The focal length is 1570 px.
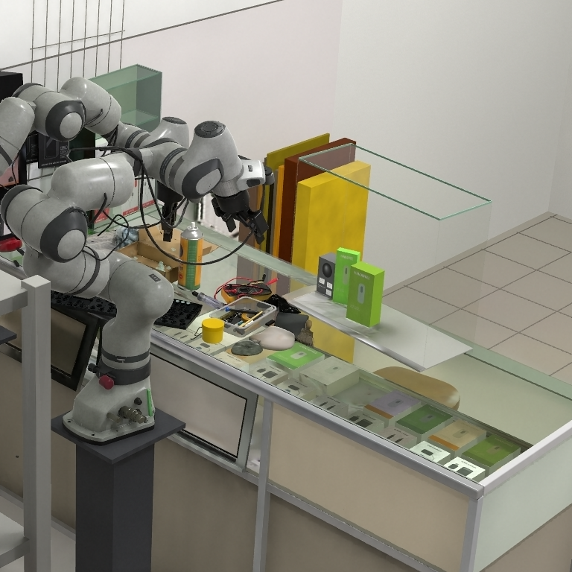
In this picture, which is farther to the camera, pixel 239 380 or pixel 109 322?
pixel 239 380

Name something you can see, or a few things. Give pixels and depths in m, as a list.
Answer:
- spray can (194, 242): 4.302 m

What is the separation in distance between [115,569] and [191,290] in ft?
2.997

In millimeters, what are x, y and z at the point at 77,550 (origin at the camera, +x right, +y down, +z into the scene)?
(-506, 643, 3817)

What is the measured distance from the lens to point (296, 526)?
13.155 feet

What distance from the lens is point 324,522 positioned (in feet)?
12.920

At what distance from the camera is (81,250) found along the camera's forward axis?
10.727 feet

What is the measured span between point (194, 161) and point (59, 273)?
40.4cm

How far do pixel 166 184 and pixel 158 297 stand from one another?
26.5 centimetres

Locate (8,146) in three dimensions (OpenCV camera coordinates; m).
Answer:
(-0.686, -0.345, 3.883)

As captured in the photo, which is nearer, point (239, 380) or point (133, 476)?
point (133, 476)

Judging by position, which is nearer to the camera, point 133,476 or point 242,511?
point 133,476

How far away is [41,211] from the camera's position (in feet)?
10.648

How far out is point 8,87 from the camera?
4398mm

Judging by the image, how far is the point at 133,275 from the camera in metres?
3.491

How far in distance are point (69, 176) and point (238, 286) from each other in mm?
1149

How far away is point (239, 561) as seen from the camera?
4.201m

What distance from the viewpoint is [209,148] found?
349.3 centimetres
